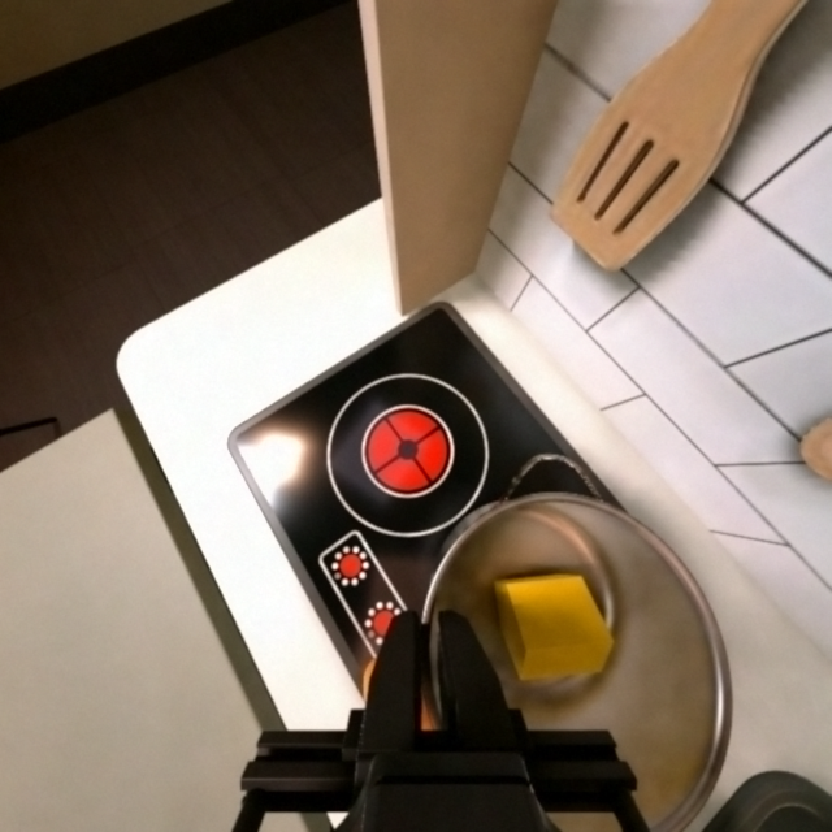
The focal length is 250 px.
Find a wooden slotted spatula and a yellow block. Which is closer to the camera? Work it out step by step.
Wooden slotted spatula: at (701, 116), depth ≈ 6.5 cm
Yellow block: at (542, 635), depth ≈ 11.2 cm
Compare the depths: 6.5 < 11.2
Closer to the camera: wooden slotted spatula
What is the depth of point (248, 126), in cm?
101.4
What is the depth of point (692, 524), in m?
0.163
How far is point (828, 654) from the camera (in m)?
0.144
